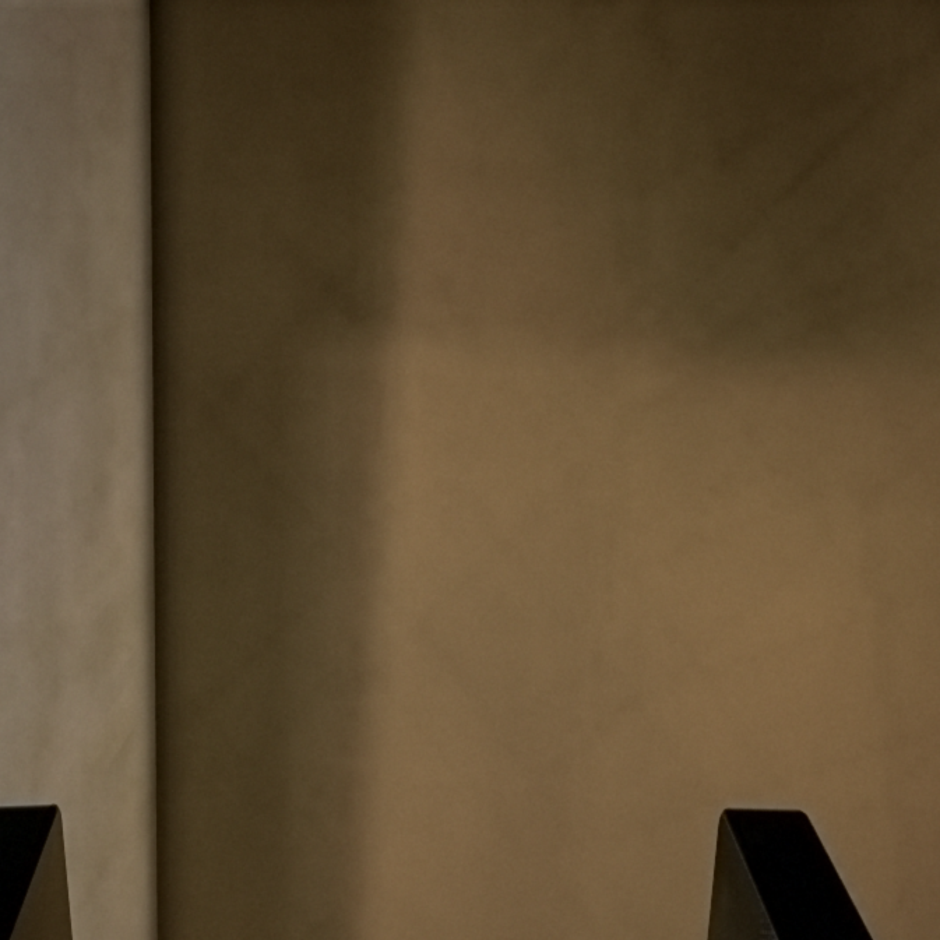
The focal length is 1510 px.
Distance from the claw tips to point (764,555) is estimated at 0.24 meters.
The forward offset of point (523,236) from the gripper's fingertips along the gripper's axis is 0.23 meters.
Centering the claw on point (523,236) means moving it 0.03 meters to the right and 0.02 meters up.
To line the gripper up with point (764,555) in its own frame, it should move 0.09 meters to the right and 0.05 meters down.
